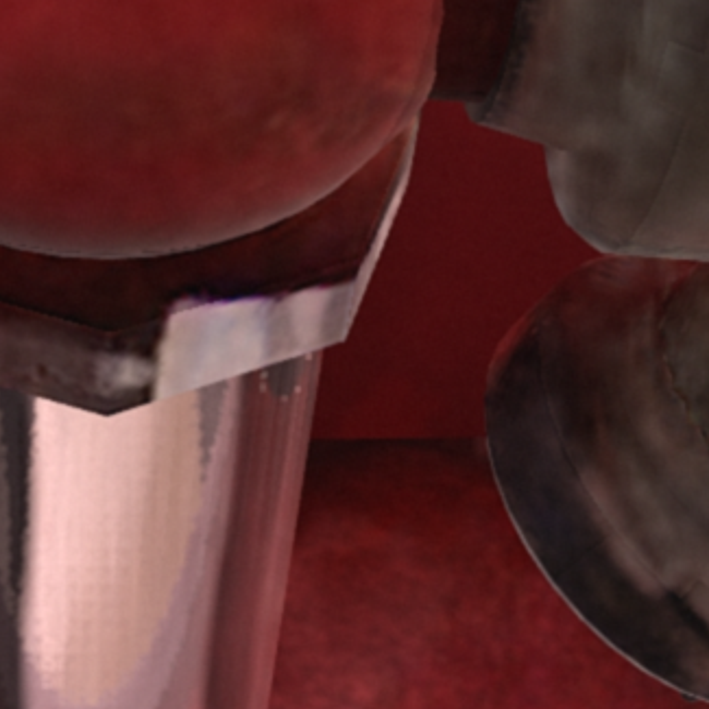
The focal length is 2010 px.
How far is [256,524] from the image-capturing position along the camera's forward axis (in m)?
0.35

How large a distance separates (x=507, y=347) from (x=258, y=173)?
0.505ft

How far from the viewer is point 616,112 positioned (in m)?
0.27

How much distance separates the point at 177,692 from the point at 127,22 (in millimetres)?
163

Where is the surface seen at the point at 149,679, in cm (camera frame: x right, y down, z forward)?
(-3.7, 5.8, 35.8)

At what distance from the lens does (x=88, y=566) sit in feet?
1.08

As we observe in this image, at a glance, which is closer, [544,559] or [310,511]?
[544,559]

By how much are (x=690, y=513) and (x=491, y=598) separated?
0.14 m

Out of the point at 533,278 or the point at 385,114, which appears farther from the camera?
the point at 533,278

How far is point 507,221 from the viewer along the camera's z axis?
49.6 centimetres

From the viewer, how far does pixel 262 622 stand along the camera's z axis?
1.232 ft

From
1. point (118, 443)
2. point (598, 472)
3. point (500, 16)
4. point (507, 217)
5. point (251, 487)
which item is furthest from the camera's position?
point (507, 217)

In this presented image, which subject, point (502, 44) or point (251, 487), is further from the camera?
point (251, 487)

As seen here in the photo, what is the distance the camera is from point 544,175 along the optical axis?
0.49 m

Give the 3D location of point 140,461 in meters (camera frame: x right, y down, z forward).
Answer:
(-0.034, 0.017, 0.315)

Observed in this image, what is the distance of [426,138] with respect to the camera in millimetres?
474

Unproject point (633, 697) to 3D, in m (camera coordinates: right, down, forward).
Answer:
(0.069, 0.085, 0.495)

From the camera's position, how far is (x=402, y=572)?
1.688 ft

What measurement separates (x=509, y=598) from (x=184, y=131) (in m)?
0.28

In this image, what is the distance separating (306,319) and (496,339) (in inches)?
9.09

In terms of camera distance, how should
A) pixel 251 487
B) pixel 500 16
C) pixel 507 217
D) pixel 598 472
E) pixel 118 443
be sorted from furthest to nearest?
pixel 507 217
pixel 598 472
pixel 251 487
pixel 118 443
pixel 500 16

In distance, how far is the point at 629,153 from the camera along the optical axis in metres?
0.26
